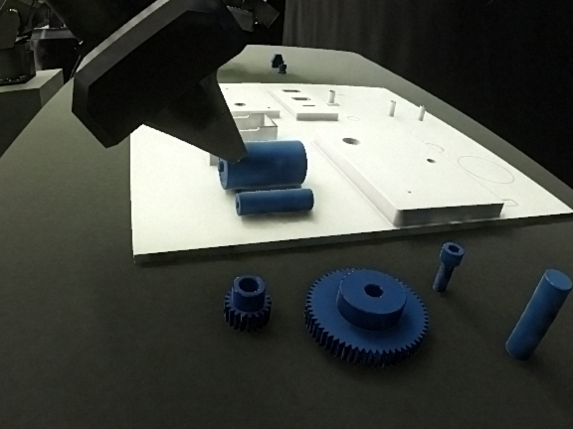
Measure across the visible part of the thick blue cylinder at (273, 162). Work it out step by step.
Actual size ~ 6.2 cm
Edges: (217, 167), (307, 160)
Size in the image = sqrt((307 - 217)**2 + (167 - 160)**2) = 90 px
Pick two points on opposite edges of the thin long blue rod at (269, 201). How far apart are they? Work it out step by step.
Actual size ~ 5.1 cm
Edges: (235, 204), (314, 198)
Size in the image = sqrt((314 - 235)**2 + (204 - 198)**2) = 79 px
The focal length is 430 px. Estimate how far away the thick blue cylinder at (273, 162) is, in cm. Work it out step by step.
Distance = focal length * actual size / size in the image = 430 * 6.2 / 90 = 29.6 cm
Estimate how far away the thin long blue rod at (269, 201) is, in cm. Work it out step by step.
Distance = focal length * actual size / size in the image = 430 * 5.1 / 79 = 27.8 cm
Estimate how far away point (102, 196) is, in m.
0.30
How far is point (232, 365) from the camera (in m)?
0.18
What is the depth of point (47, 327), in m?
0.19
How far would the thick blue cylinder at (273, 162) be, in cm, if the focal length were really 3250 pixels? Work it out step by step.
Distance = focal length * actual size / size in the image = 3250 * 6.2 / 90 = 223.9 cm
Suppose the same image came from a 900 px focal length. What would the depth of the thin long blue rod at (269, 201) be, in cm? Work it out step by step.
Distance = focal length * actual size / size in the image = 900 * 5.1 / 79 = 58.1 cm
